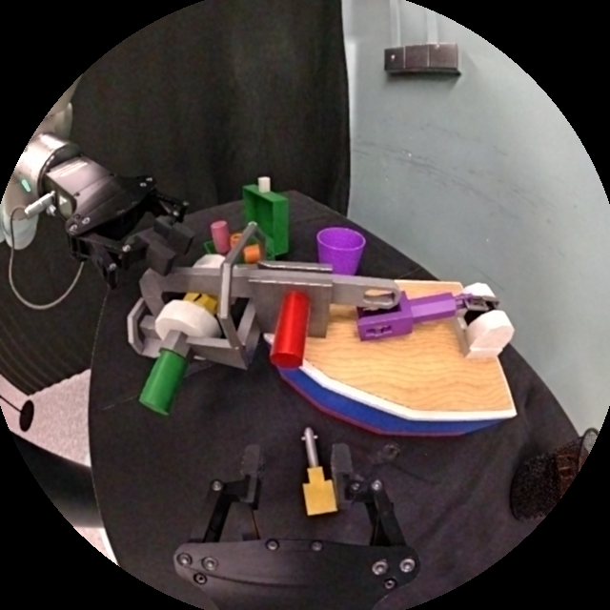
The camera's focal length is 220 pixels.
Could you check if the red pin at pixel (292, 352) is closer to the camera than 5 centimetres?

No

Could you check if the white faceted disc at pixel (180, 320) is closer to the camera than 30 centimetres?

Yes

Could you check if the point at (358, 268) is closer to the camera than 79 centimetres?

Yes

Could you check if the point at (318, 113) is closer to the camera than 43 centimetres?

No

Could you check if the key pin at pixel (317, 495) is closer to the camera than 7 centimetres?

No

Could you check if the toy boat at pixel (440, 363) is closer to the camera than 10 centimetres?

No

